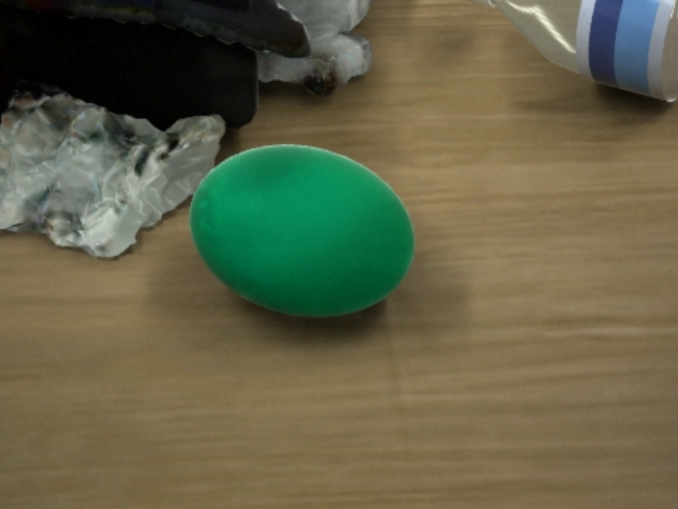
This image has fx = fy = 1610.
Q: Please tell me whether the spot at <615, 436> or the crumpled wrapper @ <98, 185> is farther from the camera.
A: the crumpled wrapper @ <98, 185>
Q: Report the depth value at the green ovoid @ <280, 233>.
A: 48.4 cm
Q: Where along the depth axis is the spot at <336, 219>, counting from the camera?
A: 48.4 cm
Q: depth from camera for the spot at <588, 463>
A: 45.6 cm
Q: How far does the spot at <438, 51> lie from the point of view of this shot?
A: 64.3 cm
